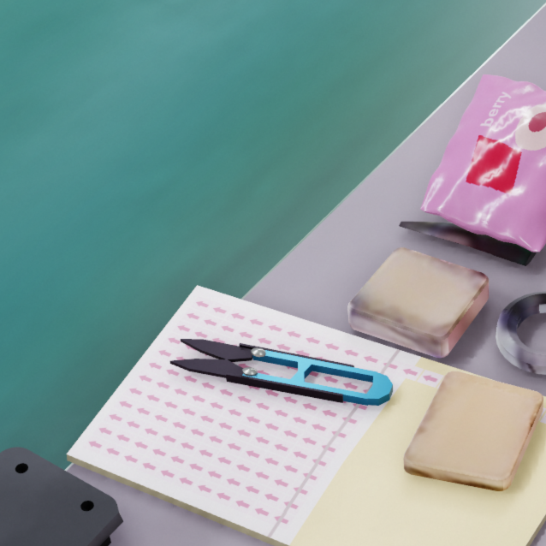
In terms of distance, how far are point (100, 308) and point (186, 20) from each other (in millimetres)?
251

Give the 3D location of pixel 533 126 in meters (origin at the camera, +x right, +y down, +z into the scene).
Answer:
(0.136, -0.076, 0.990)

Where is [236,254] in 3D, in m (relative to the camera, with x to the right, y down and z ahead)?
(-0.019, -0.010, 1.019)

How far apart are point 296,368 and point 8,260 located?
0.199 m

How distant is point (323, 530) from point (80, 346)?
7.70 inches

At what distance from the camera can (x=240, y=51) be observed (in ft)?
3.761

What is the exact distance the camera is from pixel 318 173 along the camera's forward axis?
41.75 inches

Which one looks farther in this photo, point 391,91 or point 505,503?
point 391,91

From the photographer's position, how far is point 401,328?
916 mm

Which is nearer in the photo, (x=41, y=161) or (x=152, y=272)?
(x=152, y=272)

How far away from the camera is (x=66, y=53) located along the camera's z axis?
1160 millimetres

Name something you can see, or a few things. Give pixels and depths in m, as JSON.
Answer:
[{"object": "tan block", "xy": [409, 310], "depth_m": 0.923}, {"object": "pink packet", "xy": [498, 140], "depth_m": 0.982}, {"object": "glossy grey rings", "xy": [521, 353], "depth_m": 0.904}]

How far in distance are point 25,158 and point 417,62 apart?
0.779 feet

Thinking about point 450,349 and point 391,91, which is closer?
point 450,349

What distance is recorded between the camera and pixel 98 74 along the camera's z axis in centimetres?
114.3

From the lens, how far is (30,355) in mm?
978

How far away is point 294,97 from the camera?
1111 millimetres

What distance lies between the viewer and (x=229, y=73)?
3.715 ft
